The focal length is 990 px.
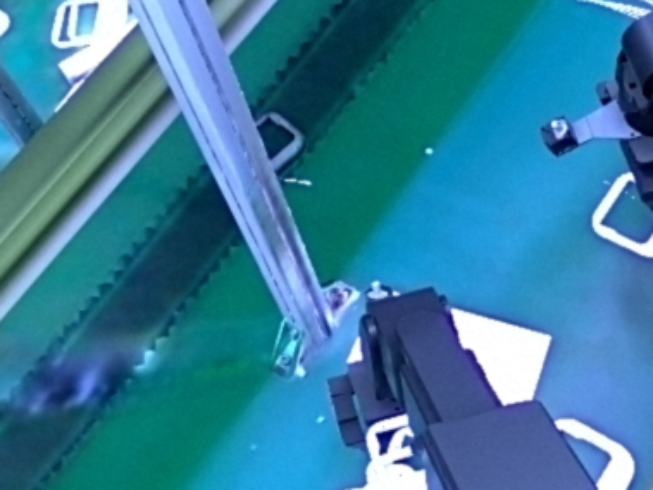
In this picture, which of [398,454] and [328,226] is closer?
[398,454]

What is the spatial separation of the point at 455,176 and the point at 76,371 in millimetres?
491

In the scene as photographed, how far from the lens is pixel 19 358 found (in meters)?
1.148

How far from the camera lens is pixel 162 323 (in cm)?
113.8

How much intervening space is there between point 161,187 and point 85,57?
0.820 feet

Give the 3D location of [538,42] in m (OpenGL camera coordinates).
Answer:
(0.260, 0.249, -1.243)

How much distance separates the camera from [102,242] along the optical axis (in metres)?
1.211

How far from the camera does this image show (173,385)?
3.596 ft

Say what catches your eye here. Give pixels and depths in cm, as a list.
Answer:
- upright post (200, 76): 69.4 cm

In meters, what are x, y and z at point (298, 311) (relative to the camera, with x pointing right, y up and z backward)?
(-0.028, -0.067, -1.000)

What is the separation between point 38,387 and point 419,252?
46.0 centimetres

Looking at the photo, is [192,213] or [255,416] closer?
[255,416]

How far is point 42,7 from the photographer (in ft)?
4.711

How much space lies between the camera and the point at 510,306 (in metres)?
1.072

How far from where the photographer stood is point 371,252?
1134 mm

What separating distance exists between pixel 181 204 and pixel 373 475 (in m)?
0.425

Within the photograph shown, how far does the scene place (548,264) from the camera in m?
1.089

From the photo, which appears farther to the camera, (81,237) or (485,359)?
(81,237)
